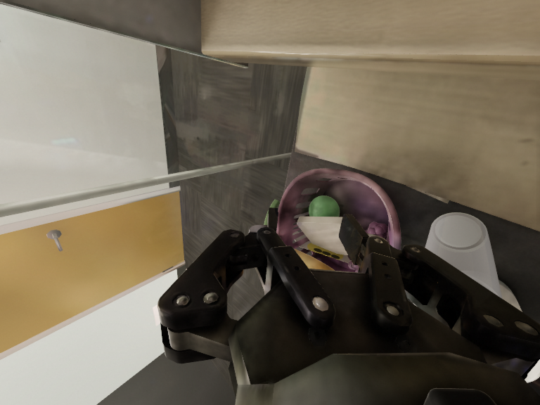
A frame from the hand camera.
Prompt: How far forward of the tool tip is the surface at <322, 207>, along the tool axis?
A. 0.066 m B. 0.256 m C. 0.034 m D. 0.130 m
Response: D.

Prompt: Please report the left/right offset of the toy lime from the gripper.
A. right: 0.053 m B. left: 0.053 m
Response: A.

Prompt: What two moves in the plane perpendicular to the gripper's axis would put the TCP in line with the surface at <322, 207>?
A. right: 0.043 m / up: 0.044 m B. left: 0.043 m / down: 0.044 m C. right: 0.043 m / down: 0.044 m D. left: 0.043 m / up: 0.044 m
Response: C.

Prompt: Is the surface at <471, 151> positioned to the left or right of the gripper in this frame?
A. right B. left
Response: A.

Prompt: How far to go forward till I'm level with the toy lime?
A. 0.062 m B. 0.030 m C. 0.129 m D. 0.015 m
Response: C.

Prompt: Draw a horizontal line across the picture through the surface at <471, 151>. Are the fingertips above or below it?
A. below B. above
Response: A.

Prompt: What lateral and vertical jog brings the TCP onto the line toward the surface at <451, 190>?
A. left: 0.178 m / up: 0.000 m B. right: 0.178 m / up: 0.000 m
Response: B.

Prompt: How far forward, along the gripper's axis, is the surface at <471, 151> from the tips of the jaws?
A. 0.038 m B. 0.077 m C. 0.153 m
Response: B.

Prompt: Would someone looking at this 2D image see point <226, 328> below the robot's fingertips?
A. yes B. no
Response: A.

